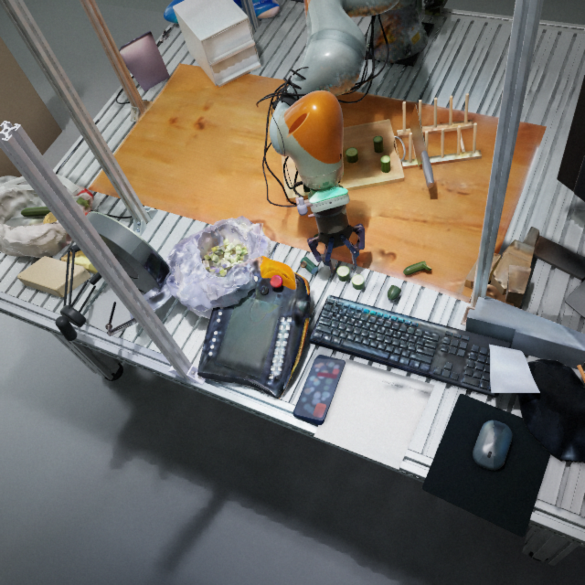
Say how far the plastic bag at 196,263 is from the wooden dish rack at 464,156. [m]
0.79 m

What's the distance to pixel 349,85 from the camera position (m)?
1.38 m

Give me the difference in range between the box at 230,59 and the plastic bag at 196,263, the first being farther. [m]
0.48 m

